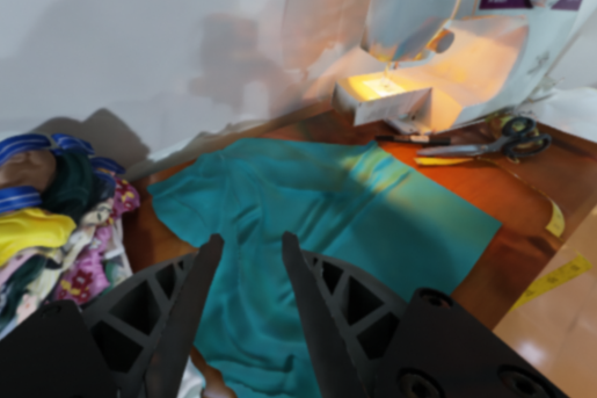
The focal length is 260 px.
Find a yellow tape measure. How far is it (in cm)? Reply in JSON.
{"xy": [547, 280], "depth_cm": 37.9}
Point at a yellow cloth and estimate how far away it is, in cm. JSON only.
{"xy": [1, 234], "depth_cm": 21.8}
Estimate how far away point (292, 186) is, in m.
0.423
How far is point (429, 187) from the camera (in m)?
0.436
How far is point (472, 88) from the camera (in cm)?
49.7
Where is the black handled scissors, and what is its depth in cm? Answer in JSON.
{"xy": [454, 151], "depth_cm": 49.5}
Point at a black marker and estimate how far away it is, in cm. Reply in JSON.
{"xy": [442, 140], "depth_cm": 50.1}
